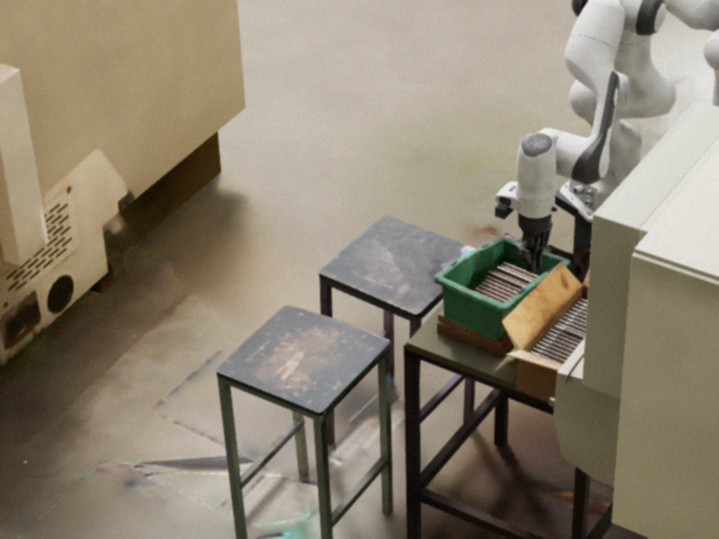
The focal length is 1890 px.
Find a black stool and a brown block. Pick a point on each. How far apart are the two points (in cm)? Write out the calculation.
Black stool: pixel (329, 363), depth ≈ 455.7 cm
Brown block: pixel (451, 327), depth ≈ 442.8 cm
Offset across the image ≈ 30.3 cm
Depth offset = 455.7 - 442.8 = 12.9 cm
Distance = √(offset across the image² + depth offset²) = √(30.3² + 12.9²) = 32.9 cm
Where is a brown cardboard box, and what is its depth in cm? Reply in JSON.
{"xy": [571, 291], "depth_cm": 439.4}
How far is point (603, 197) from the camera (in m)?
4.73
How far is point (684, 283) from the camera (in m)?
3.51
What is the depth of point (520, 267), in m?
4.57
